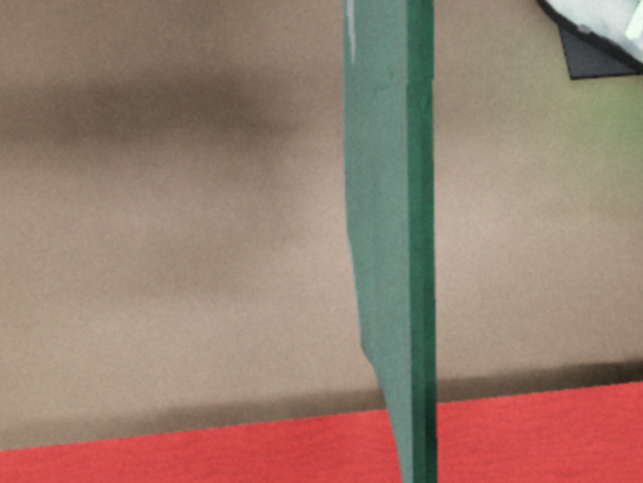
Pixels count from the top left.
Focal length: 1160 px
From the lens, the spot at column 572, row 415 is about 59 cm away.
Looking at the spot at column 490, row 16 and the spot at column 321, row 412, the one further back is the spot at column 490, row 16.
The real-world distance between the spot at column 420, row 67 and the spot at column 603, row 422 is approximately 44 cm.
